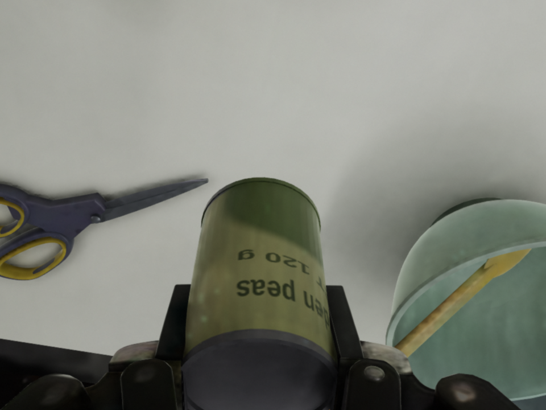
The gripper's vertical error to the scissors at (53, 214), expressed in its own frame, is 0.05 m down.
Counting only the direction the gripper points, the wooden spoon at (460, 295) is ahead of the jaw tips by 0.15 m.
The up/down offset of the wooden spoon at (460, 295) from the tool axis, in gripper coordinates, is 0.09 m down.
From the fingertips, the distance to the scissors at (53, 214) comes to 0.26 m.
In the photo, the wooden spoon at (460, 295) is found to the right of the gripper.
